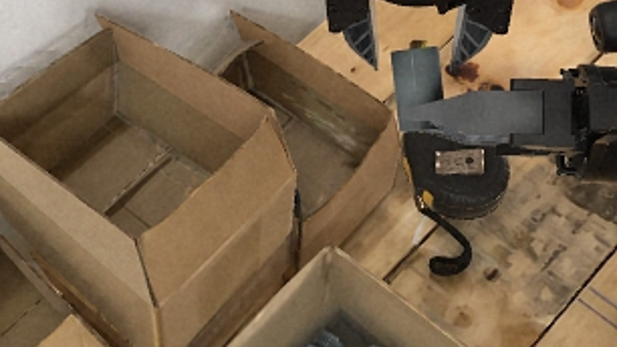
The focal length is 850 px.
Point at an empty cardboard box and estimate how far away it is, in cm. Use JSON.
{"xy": [103, 160], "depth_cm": 63.2}
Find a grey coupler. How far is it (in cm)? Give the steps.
Pixel: (424, 79)
Opposite edges: (414, 48), (423, 130)
Size in pixels = √((423 - 414)² + (130 - 48)²) = 82 px
Real size ≈ 4.8 cm
Depth = focal length × real size / size in pixels = 850 × 4.8 / 82 = 49.8 cm
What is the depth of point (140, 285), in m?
0.478
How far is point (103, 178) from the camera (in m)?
0.623
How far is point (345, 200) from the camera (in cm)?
63.6
